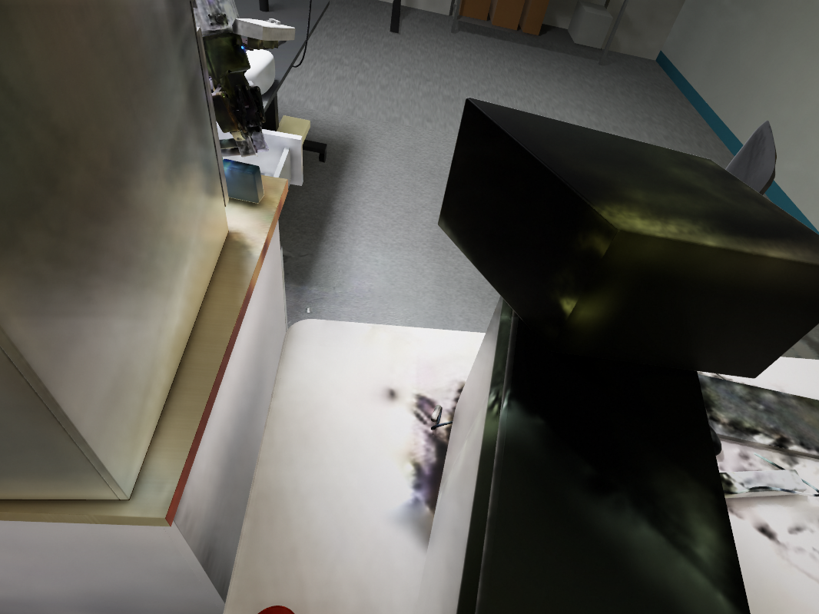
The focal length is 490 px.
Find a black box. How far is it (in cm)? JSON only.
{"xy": [577, 269], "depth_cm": 45.0}
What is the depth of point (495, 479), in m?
0.418
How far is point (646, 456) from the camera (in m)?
0.458
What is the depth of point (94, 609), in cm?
92.7
